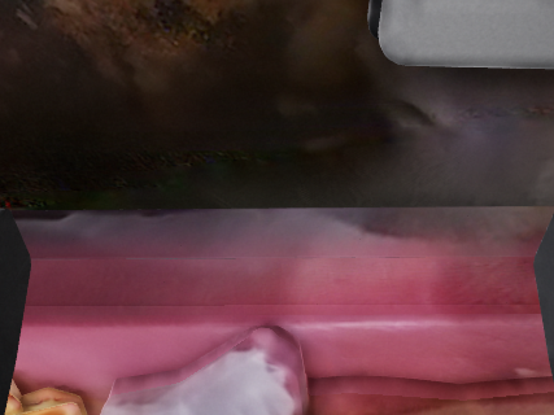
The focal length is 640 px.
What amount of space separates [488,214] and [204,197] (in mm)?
779

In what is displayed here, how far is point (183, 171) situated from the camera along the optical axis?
4.185ft

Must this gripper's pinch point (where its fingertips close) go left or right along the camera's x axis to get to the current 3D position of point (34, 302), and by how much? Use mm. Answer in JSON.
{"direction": "left", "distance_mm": 220}

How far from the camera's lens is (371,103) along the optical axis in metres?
1.143

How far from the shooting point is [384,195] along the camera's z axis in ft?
4.284

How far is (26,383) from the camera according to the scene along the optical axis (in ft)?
2.111

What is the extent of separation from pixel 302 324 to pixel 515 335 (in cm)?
18.8

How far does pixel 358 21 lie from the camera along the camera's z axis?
103.0 cm

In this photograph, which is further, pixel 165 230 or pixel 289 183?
pixel 289 183

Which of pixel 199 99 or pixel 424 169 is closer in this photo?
pixel 199 99

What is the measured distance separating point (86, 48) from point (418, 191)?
68.6cm

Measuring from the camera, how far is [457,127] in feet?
3.862

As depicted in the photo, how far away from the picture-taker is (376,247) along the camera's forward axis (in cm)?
61.4

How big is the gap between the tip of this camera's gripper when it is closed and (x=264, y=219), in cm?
53.5

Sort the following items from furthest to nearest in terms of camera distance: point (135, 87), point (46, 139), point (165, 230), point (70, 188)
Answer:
point (70, 188) → point (46, 139) → point (135, 87) → point (165, 230)

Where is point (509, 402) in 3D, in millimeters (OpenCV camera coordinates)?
(215, 181, 592)

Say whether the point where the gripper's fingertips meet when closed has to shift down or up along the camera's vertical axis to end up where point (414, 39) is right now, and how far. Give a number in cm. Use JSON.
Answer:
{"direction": "up", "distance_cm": 22.4}

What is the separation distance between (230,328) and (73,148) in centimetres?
78.8

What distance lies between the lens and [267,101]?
3.766 ft

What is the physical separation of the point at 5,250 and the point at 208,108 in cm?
107.8

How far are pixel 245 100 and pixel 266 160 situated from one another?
5.72 inches

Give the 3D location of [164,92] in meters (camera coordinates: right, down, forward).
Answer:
(-0.201, -0.204, 1.141)

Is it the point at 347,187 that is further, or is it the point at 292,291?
the point at 347,187

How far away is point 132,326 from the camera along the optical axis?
1.880 feet

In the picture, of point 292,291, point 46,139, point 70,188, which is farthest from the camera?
point 70,188

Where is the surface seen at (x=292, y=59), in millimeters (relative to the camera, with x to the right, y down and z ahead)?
(26, -251, 1083)

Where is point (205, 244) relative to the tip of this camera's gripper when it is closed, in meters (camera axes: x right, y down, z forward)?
(-0.071, 0.032, 0.516)
